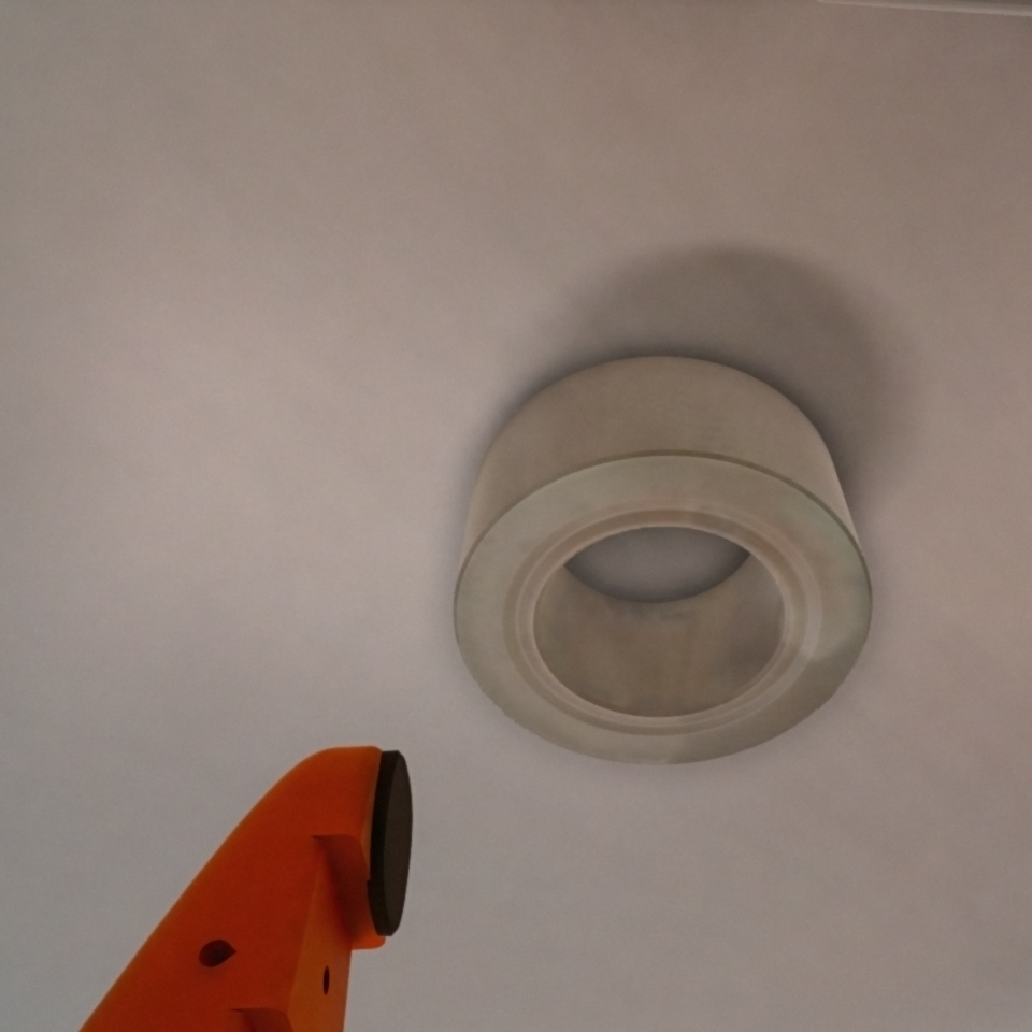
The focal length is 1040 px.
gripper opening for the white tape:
1.6 in
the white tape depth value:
3.8 in
